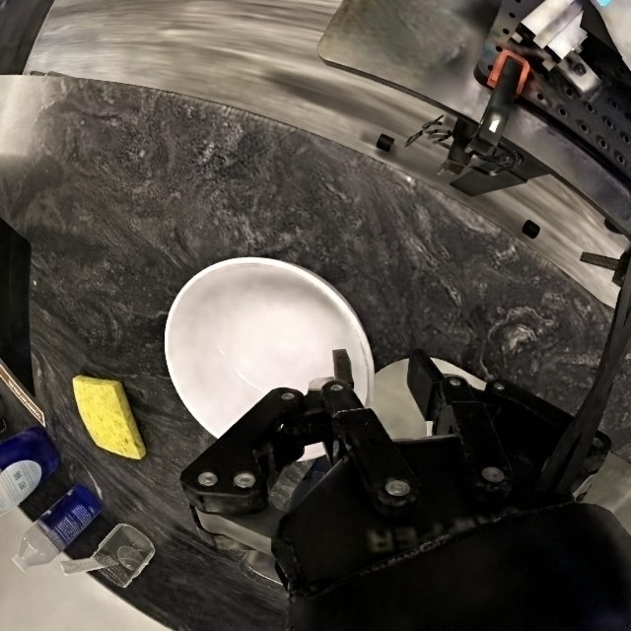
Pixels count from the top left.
The clear jar located at [122, 566] is how far from point [561, 423]?
a. 71 inches b. 20 inches c. 38 inches
-> b
For this photo, is the yellow sponge located at [100, 405] or point [390, 175] closer to the camera?
a. point [390, 175] b. the yellow sponge located at [100, 405]
-> a
Compute the depth of the whitish-grey strip located at [70, 569] in camera coordinates.
a. 4 inches b. 9 inches c. 20 inches d. 42 inches
-> b
